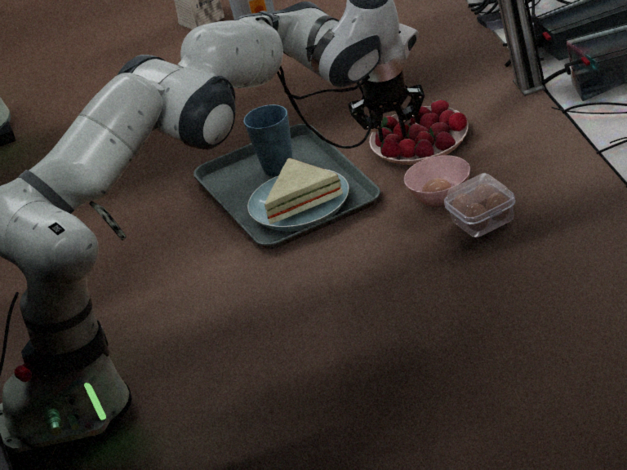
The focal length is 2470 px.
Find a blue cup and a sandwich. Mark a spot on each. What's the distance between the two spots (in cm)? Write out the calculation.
Blue cup: pixel (275, 151), depth ≈ 449.0 cm
Sandwich: pixel (300, 191), depth ≈ 434.9 cm
Offset in the image plane ≈ 8.8 cm
Depth offset = 449.0 − 434.9 = 14.1 cm
Distance = √(offset in the image plane² + depth offset²) = √(8.8² + 14.1²) = 16.6 cm
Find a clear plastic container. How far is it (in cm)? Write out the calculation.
Position in the image: (468, 204)
Edge pixels: (450, 212), (506, 186)
Apparent size = √((506 − 450)² + (212 − 186)²) = 62 px
Actual size ≈ 10.5 cm
Depth = focal length × actual size / apparent size = 2470 × 10.5 / 62 = 418.3 cm
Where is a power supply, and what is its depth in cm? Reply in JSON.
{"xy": [594, 69], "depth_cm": 455.6}
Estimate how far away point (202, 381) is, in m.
4.049
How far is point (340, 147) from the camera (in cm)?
434.6
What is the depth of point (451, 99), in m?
4.634
